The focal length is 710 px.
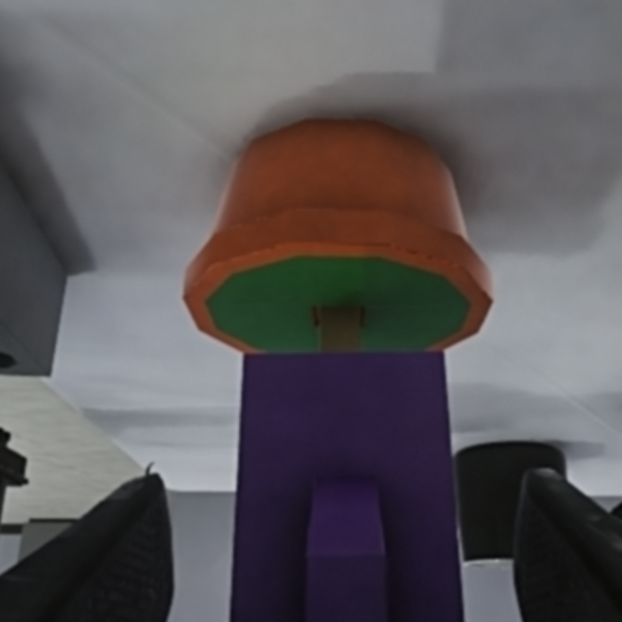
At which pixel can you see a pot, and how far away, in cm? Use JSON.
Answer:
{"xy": [303, 240], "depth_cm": 17.6}

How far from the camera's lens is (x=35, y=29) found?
0.588 feet

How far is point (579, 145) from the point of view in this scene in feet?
0.693

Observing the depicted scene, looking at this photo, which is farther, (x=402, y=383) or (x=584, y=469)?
(x=584, y=469)

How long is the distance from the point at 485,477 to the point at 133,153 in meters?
0.409

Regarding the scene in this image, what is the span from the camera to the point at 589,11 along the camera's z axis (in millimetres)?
166

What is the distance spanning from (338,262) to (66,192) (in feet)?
0.362

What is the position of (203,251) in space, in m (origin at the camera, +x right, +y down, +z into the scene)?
(-0.029, -0.016, 0.198)

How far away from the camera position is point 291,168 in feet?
0.642

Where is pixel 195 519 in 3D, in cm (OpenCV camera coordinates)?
(-13.4, 24.4, 82.8)

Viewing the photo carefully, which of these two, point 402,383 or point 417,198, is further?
point 417,198

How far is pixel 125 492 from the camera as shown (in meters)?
0.110

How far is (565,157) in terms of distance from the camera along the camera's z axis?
216mm

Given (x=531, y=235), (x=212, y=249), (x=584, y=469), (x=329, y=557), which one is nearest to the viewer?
(x=329, y=557)

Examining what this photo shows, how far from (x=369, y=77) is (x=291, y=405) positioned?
10.6cm

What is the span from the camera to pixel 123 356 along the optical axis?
39.0 centimetres

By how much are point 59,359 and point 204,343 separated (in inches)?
3.47

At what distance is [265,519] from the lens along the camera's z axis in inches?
4.35
